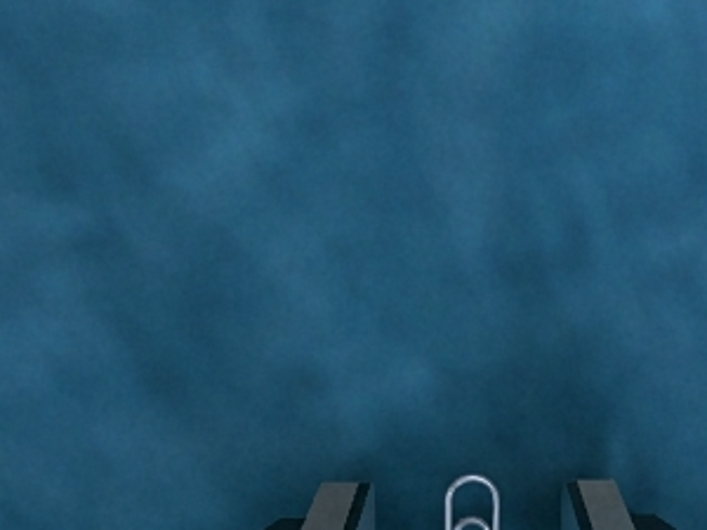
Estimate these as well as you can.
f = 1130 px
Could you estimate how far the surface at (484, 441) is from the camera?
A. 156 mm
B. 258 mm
A
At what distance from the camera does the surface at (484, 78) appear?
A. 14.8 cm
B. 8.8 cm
A
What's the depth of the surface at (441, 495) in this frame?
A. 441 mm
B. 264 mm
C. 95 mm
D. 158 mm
D
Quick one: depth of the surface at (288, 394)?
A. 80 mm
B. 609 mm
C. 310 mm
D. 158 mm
D
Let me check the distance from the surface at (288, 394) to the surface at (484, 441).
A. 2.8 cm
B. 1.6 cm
A
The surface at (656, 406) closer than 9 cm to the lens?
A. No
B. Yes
A
